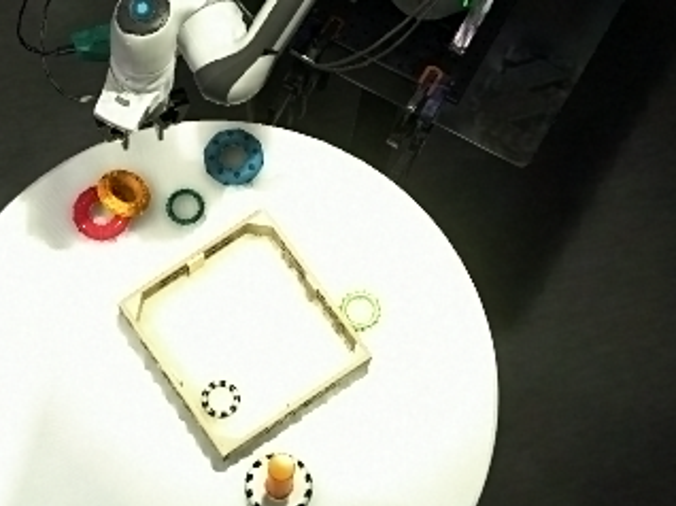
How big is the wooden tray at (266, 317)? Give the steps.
Physical size: about 30.5 cm
Edges: (191, 253), (299, 411)
Apparent size = sqrt((299 - 191)^2 + (411 - 253)^2) = 191 px
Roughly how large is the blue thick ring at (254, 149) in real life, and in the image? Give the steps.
Physical size: about 9.8 cm
Edges: (212, 178), (254, 136)
Apparent size = sqrt((254 - 212)^2 + (178 - 136)^2) = 59 px
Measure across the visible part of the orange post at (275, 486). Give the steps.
Physical size: about 10.4 cm
Edges: (244, 486), (312, 486)
Apparent size = 312 - 244 = 68 px
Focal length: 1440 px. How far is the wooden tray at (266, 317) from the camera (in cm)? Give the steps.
Distance from the camera = focal length * physical size / apparent size = 1440 * 30.5 / 191 = 229.9 cm
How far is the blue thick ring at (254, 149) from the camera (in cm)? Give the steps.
Distance from the camera = focal length * physical size / apparent size = 1440 * 9.8 / 59 = 239.2 cm
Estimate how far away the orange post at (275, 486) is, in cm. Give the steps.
Distance from the camera = focal length * physical size / apparent size = 1440 * 10.4 / 68 = 220.2 cm
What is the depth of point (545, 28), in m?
2.37
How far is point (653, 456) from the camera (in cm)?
328.4
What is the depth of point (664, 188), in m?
3.41
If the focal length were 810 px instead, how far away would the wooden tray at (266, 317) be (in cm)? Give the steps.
Distance from the camera = focal length * physical size / apparent size = 810 * 30.5 / 191 = 129.3 cm
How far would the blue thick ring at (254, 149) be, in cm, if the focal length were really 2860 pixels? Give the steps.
Distance from the camera = focal length * physical size / apparent size = 2860 * 9.8 / 59 = 475.1 cm
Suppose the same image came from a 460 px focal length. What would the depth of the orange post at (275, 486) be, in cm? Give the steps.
Distance from the camera = focal length * physical size / apparent size = 460 * 10.4 / 68 = 70.4 cm
